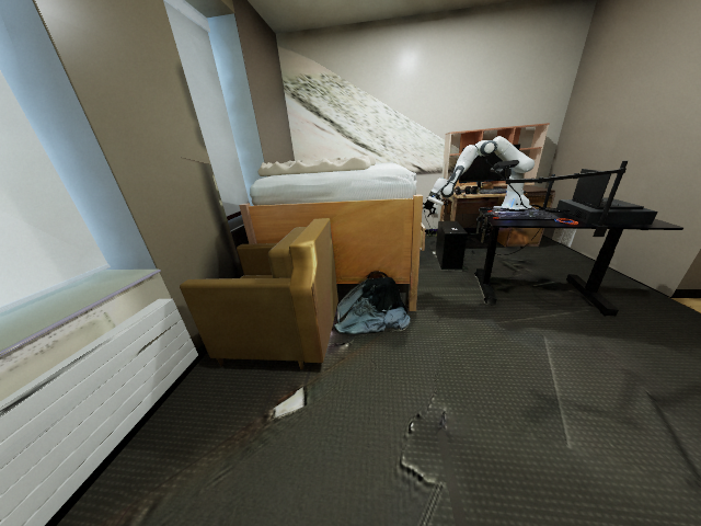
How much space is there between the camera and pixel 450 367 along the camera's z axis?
1.517m

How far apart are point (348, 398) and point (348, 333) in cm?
53.1

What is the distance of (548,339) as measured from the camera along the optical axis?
5.524ft

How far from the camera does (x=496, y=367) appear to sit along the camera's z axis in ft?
4.902

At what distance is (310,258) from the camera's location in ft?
4.234

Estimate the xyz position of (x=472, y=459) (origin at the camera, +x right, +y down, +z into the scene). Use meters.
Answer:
(0.563, 0.907, 1.060)

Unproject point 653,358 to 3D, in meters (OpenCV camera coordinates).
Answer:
(1.948, 0.617, 1.478)

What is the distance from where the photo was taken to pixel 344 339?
1819mm

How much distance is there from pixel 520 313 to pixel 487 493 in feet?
4.701

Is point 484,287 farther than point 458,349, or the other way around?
point 484,287

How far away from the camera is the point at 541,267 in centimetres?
265.9

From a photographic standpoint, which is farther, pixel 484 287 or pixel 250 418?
pixel 484 287

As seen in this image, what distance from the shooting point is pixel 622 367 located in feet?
4.710

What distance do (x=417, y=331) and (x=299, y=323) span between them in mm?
989

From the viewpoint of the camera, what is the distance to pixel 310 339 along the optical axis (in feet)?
4.609

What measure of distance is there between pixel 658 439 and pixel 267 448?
1872mm
